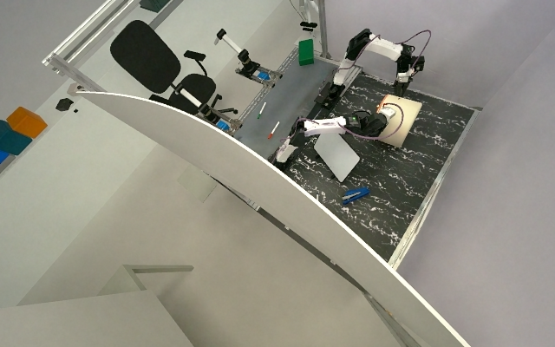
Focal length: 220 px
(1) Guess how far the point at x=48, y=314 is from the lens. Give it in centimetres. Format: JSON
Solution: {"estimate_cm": 86}
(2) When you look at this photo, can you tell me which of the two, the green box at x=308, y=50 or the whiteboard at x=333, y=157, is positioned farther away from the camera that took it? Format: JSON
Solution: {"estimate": "green box"}
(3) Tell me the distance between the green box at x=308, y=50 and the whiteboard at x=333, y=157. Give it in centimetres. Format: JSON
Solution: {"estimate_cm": 92}
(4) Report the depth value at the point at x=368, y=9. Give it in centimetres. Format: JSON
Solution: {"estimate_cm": 120}
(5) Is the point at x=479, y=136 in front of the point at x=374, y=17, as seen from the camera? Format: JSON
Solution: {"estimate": true}
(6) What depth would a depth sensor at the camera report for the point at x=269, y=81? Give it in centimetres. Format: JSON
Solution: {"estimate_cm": 168}
